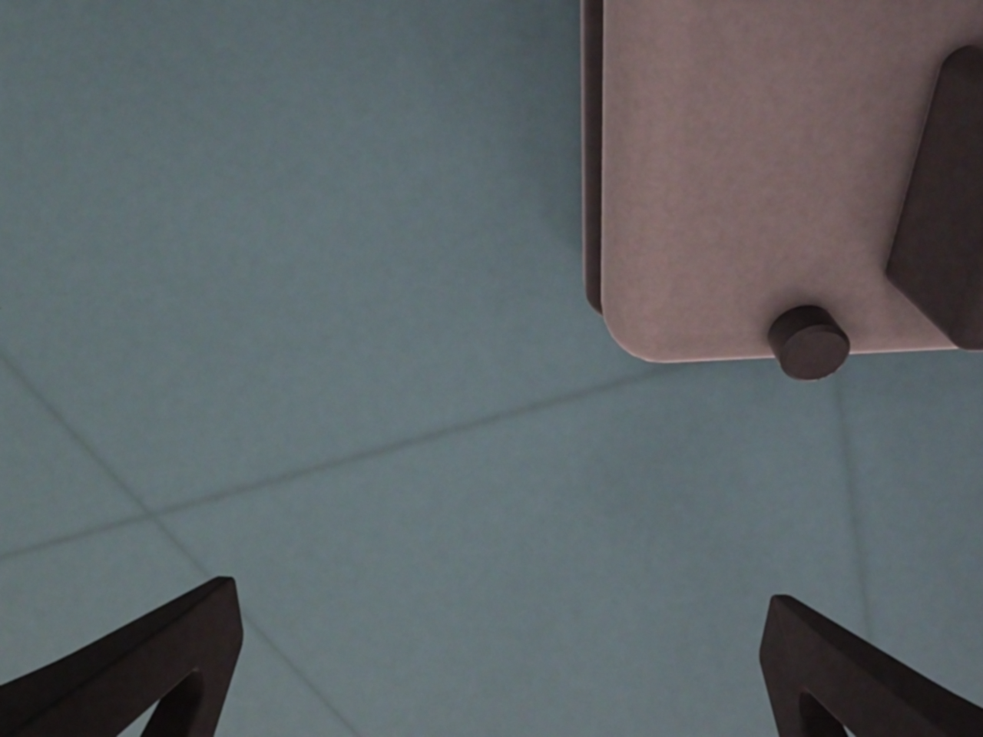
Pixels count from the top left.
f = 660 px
* **the point at (x=656, y=227) side-to-side offset relative to the gripper:** 3.3 in to the right
* **the point at (x=977, y=104) left-right relation to gripper:** right
* **measured depth of the point at (x=656, y=227):** 15.0 in
* **the point at (x=889, y=81) sideways distance from gripper:** 7.5 in to the right
